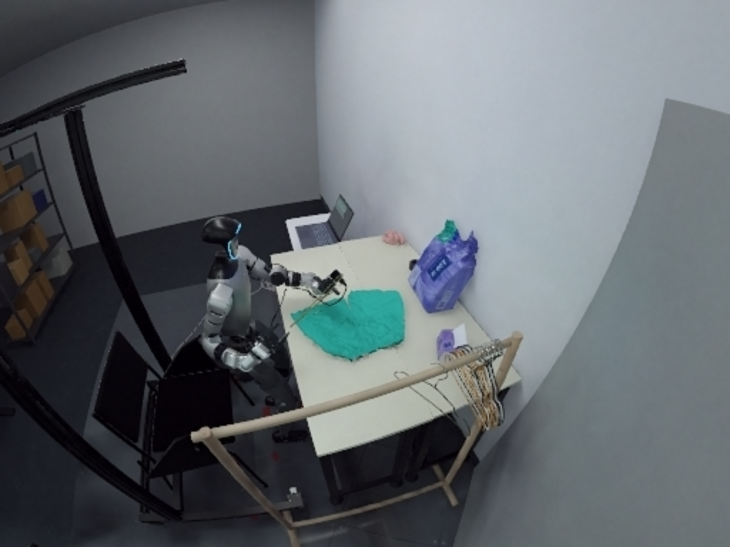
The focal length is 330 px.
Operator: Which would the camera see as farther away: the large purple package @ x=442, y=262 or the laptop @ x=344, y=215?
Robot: The laptop is more distant.
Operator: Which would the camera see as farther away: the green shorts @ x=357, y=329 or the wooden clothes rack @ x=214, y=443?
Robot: The green shorts is more distant.
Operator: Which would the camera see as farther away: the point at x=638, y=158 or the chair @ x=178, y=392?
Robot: The chair @ x=178, y=392 is more distant.
